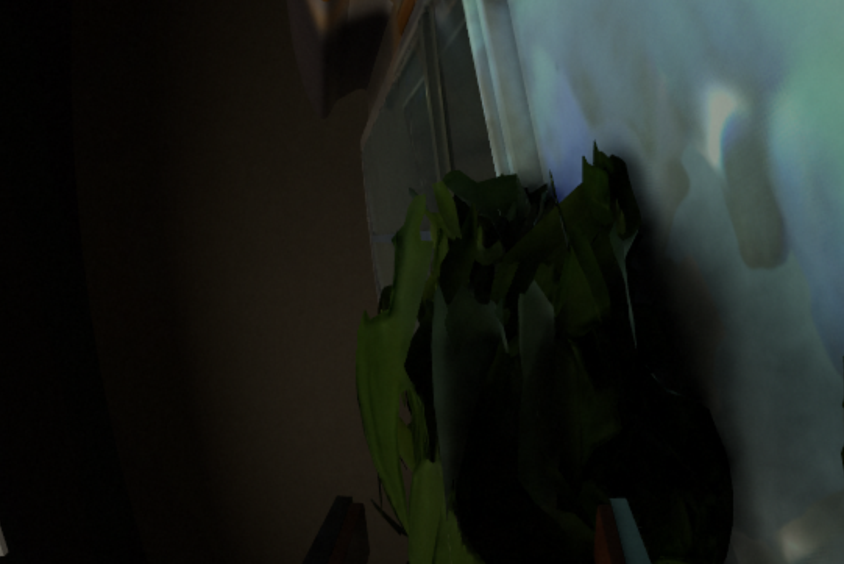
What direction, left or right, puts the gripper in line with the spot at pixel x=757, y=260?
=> Right.
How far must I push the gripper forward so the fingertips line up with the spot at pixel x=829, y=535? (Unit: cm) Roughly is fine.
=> About 8 centimeters.
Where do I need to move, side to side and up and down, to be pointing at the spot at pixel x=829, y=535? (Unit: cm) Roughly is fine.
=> Right: 14 centimeters, down: 7 centimeters.
